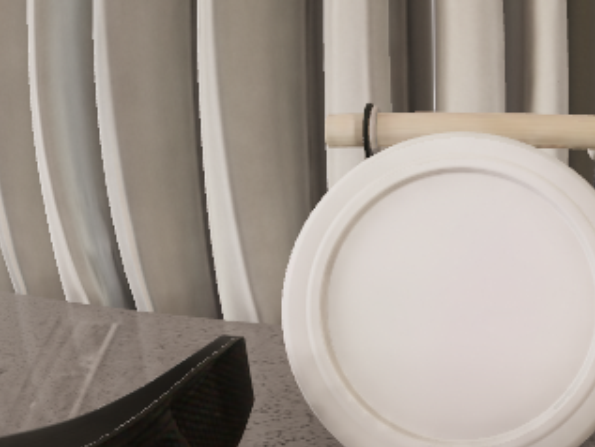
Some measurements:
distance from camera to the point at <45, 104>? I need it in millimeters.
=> 429 millimeters.
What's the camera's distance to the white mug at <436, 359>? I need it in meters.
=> 0.106 meters.
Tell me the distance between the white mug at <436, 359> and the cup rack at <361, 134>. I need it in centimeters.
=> 10.5 centimeters.
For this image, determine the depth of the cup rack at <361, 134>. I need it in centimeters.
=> 19.0 centimeters.
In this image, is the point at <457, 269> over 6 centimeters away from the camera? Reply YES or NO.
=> YES.
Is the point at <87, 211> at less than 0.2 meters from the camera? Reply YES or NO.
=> NO.
